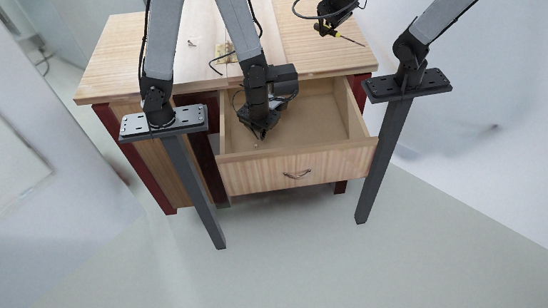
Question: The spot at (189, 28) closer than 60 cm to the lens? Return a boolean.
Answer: False

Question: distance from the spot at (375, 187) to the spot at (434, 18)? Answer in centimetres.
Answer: 65.8

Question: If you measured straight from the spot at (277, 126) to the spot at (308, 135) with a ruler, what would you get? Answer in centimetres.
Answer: 10.7

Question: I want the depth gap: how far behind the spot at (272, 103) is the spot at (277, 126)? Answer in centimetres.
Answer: 19.2

